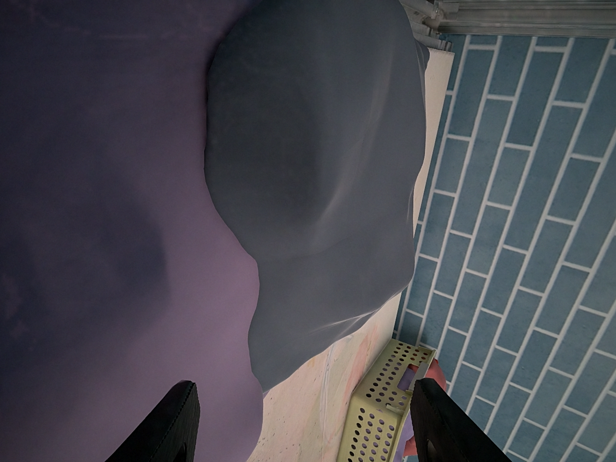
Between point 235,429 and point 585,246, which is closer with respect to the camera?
point 235,429

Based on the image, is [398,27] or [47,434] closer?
[47,434]

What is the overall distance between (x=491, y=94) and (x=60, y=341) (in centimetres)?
57.4

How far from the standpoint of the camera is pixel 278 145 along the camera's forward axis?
0.112m

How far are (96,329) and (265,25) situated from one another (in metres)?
0.096

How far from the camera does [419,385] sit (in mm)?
91

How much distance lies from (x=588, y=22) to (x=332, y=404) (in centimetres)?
55.4

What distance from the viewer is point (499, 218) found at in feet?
1.836

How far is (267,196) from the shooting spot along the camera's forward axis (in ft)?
0.402

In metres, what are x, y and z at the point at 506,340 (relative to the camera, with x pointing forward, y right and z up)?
(0.618, 0.341, -0.188)

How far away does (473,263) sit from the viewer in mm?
605

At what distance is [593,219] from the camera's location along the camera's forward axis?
19.50 inches

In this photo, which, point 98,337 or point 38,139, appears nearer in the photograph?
point 38,139

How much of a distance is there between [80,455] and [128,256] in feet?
0.191

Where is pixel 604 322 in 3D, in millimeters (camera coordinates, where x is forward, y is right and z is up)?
(529, 437, -134)

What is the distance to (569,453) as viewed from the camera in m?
0.624

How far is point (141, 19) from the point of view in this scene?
8.9 cm
